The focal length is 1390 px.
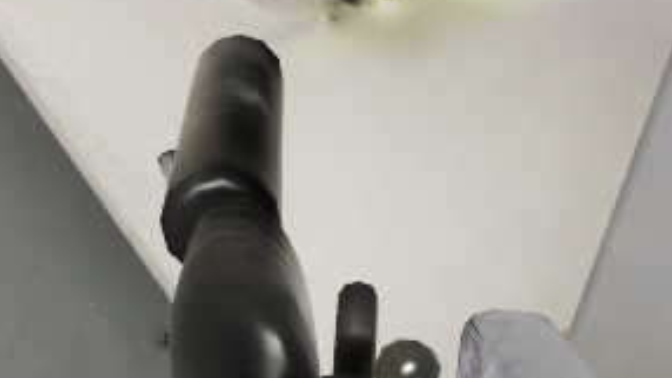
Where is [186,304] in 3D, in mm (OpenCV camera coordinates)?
(-17, 13, 157)

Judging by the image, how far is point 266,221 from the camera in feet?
0.585

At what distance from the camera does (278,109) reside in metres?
0.231

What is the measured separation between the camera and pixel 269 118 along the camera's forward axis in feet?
0.720

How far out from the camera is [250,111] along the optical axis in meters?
0.215

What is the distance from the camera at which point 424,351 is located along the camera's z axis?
0.460ft

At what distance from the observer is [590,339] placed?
273mm

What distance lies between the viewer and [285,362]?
14.7 cm

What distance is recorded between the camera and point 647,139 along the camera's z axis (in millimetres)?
233

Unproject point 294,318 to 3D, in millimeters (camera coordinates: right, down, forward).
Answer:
(-4, 14, 151)

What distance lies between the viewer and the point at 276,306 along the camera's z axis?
0.150 m

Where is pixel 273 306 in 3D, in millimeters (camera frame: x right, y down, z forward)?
(-7, 13, 150)
